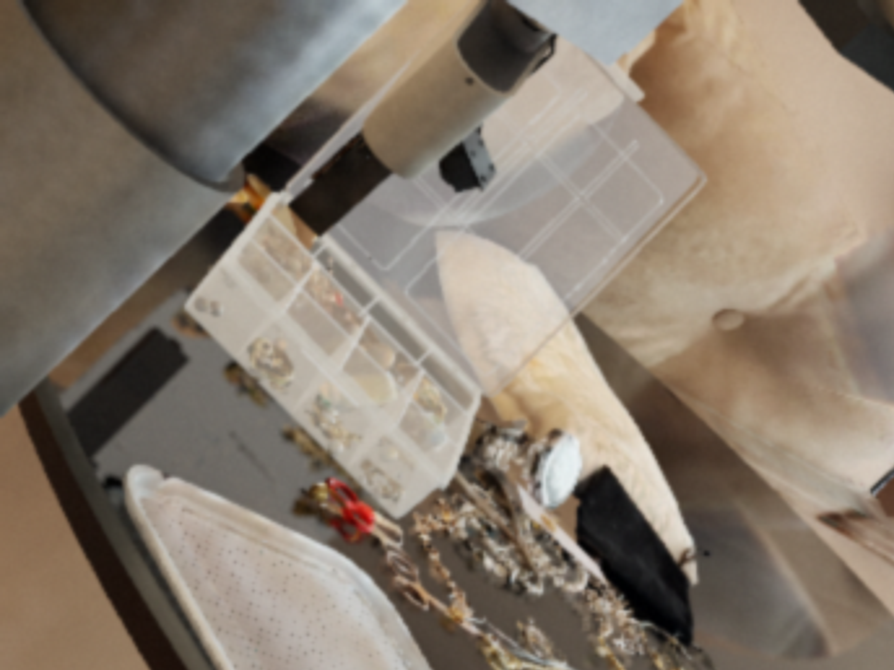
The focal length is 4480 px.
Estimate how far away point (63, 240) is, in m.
2.051
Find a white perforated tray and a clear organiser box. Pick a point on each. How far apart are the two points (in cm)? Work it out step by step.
White perforated tray: pixel (349, 666), depth ~ 229.1 cm
Clear organiser box: pixel (328, 344), depth ~ 256.7 cm
Difference across the image ~ 16.9 cm
Depth difference = 256.7 - 229.1 = 27.6 cm
Straight-line distance = sqrt(difference across the image**2 + depth difference**2) = sqrt(16.9**2 + 27.6**2) = 32.4 cm
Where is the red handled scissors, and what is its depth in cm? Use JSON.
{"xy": [372, 515], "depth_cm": 249.1}
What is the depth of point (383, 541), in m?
2.486
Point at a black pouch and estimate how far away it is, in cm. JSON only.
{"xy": [614, 525], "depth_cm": 279.7}
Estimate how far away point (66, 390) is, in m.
2.269
